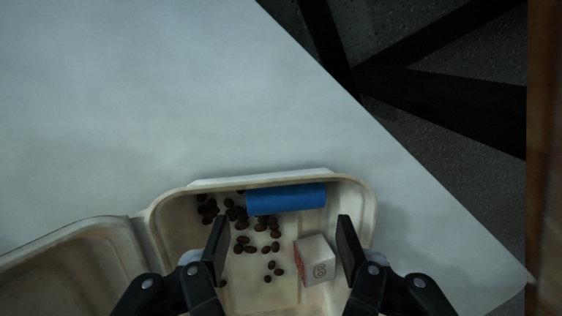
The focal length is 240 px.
(1) tool tip to pixel (283, 132), distance please
Report lengths in mm.
Solution: 64
(2) what sideways move puts the gripper in line with the wooden cube seen at (306, 257) (mm)?
Solution: right 21
(3) Tell me the horizontal and vertical moves to align the end effector with pixel (196, 178). Report lengths in mm.
Solution: left 69 and up 10
(4) Is the robot's tool lined up with pixel (246, 243), allowing 30 millimetres of error?
Solution: Nope.
(5) Distance the end effector must still advance to draw level with the wooden cube seen at (306, 257) (mm)?
Solution: 19
(6) In camera terms, does the TCP go up or down to point at the wooden cube seen at (306, 257)?
Solution: down
